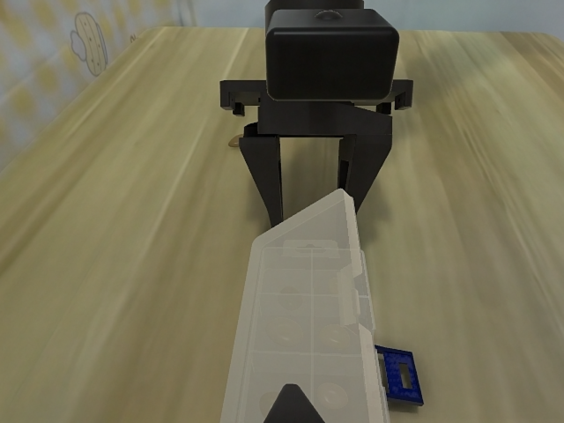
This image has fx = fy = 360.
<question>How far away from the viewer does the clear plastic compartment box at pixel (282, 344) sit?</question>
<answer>14.5 centimeters.</answer>
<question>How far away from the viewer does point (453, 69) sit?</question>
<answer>44.1 centimeters.</answer>
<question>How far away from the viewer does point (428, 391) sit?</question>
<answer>18.3 centimeters.</answer>
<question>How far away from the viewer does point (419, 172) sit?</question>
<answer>30.5 centimeters.</answer>
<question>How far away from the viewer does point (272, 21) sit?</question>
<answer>12.2 centimeters.</answer>
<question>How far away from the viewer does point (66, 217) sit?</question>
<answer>27.5 centimeters.</answer>
